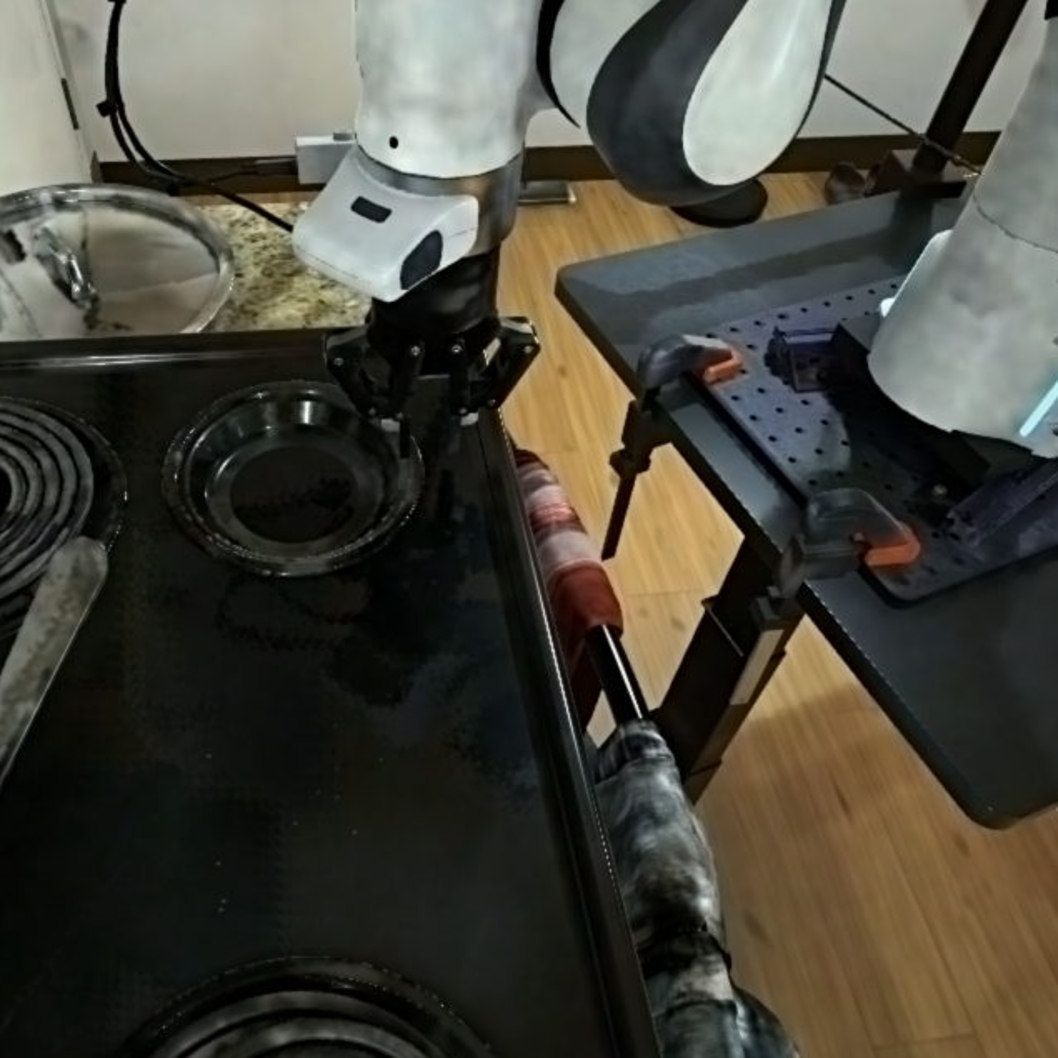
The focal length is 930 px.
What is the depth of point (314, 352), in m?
0.737
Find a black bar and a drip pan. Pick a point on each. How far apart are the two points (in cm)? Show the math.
Black bar: at (618, 700), depth ≈ 62.7 cm
Drip pan: at (280, 412), depth ≈ 71.4 cm
Difference in the image plane ≈ 31.9 cm
Depth difference = 71.4 − 62.7 = 8.7 cm
Straight-line distance = √(difference in the image plane² + depth difference²) = √(31.9² + 8.7²) = 33.1 cm
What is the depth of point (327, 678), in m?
0.560
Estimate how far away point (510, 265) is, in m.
2.381
